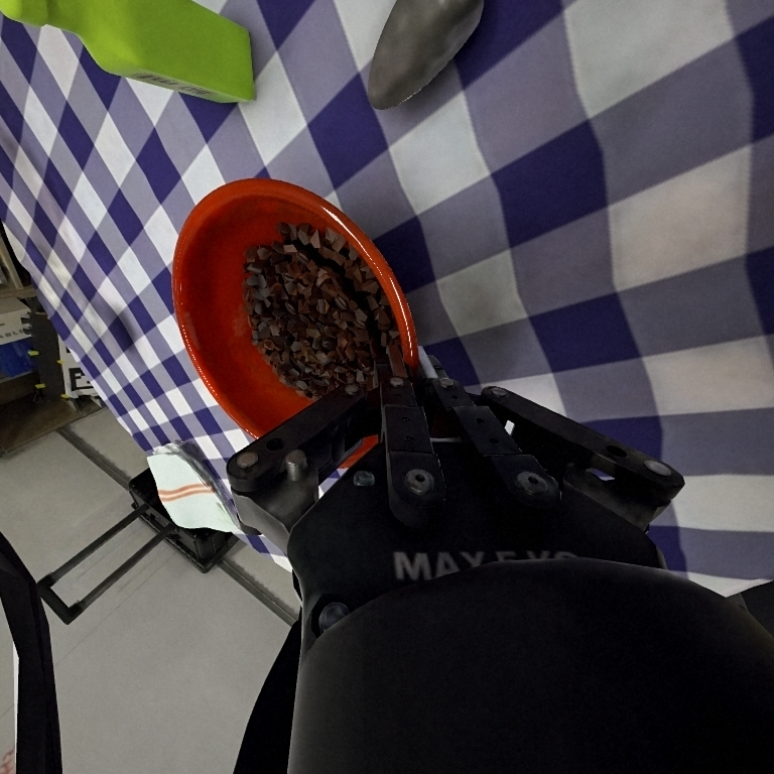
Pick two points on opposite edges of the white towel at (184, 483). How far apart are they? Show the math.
Real span ≈ 17.9 cm
Edges: (159, 446), (214, 528)
Span in pixels = sqrt((214 - 159)^2 + (528 - 446)^2) = 99 px
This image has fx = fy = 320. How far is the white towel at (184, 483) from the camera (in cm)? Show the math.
Depth = focal length * real span / span in pixels = 320 * 17.9 / 99 = 57.9 cm
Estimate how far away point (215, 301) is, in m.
0.214
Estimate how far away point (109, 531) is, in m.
1.084
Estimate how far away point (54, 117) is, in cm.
31.6
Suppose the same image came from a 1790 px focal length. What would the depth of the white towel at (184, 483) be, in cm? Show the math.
Depth = focal length * real span / span in pixels = 1790 * 17.9 / 99 = 323.6 cm
